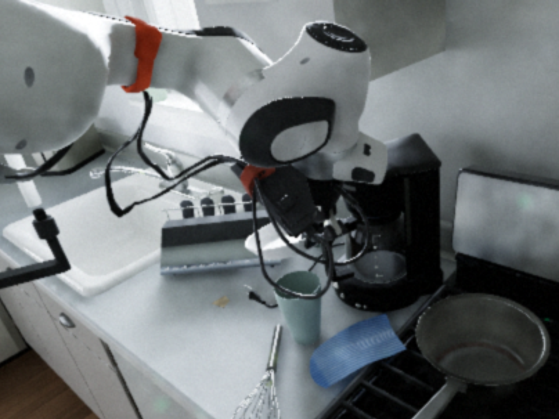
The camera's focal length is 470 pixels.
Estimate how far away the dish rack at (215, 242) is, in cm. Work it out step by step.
Physical size ≈ 17.9 cm
Edge pixels: (202, 198), (210, 270)
Apparent size = √((210 − 202)² + (270 − 198)²) = 72 px
Depth = focal length × physical size ÷ apparent size = 470 × 17.9 ÷ 72 = 116.8 cm
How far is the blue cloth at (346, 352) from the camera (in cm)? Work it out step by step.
Physical size ≈ 17.0 cm
Edge pixels: (310, 371), (392, 329)
Apparent size = √((392 − 310)² + (371 − 329)²) = 92 px
Depth = focal length × physical size ÷ apparent size = 470 × 17.0 ÷ 92 = 86.8 cm
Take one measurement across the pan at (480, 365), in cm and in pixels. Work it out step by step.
Physical size ≈ 15.3 cm
Edge pixels: (426, 364), (532, 388)
Apparent size = √((532 − 426)² + (388 − 364)²) = 109 px
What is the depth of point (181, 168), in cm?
156.3
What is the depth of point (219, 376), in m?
0.868
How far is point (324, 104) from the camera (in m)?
0.491
